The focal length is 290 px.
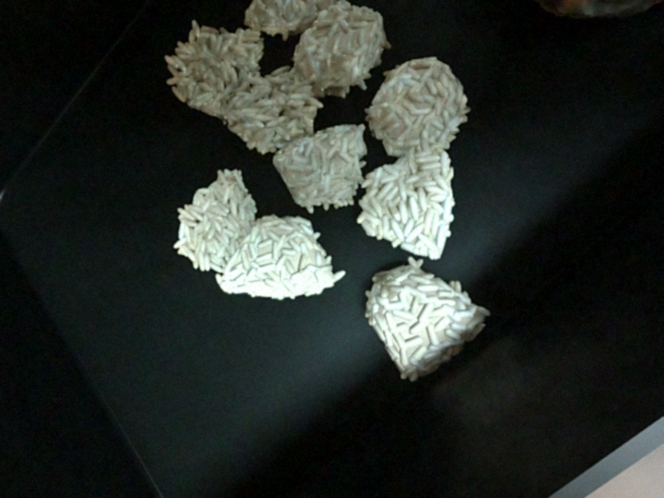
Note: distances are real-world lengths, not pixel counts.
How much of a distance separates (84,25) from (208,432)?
0.500ft

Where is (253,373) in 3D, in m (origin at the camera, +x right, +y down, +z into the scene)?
(-0.025, 0.040, 0.093)

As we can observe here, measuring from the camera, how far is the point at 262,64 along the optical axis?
0.100 m

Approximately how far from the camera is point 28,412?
0.302 ft

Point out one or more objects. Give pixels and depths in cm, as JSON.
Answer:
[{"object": "rice", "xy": [284, 121], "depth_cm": 8.6}]

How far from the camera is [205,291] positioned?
0.100 m

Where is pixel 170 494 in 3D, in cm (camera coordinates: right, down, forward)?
(-5.4, 8.3, 9.8)

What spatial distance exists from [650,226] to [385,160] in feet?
0.198

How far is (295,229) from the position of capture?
0.083 m

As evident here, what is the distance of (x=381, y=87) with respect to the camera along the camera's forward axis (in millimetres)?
81

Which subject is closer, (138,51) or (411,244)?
(411,244)

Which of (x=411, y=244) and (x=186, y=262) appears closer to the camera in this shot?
(x=411, y=244)

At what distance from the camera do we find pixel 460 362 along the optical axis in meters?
0.074

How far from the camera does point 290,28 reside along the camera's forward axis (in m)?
0.093

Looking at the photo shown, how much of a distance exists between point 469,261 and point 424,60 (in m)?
0.055

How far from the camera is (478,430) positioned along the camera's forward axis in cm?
5.3

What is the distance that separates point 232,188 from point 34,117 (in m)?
0.097
